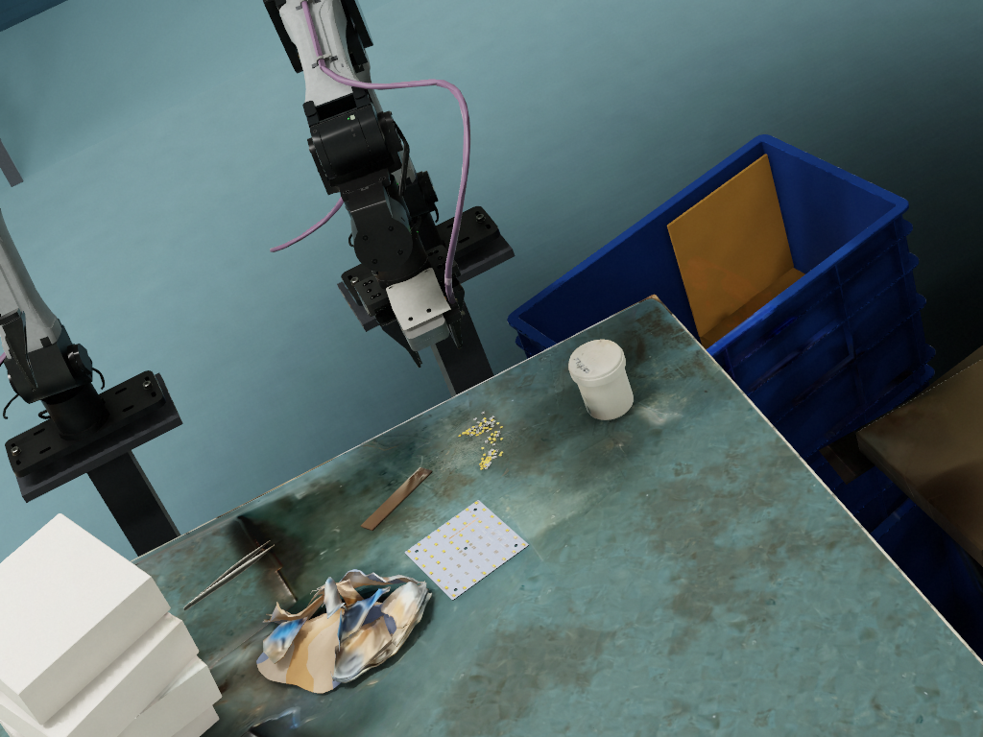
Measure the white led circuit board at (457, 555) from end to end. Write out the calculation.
Real size ≈ 10.1 cm
Edges: (428, 576), (503, 522)
Size in pixels = √((503 - 428)² + (576 - 522)²) = 92 px
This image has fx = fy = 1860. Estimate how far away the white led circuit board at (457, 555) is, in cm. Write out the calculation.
Distance from the camera = focal length · real size / size in pixels = 1860 · 10.1 / 92 = 204.2 cm
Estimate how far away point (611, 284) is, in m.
2.623
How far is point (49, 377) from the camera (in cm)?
215.3
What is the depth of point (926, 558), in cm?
241.9
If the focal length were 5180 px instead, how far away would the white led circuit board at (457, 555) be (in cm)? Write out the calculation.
Distance from the camera = focal length · real size / size in pixels = 5180 · 10.1 / 92 = 568.7 cm
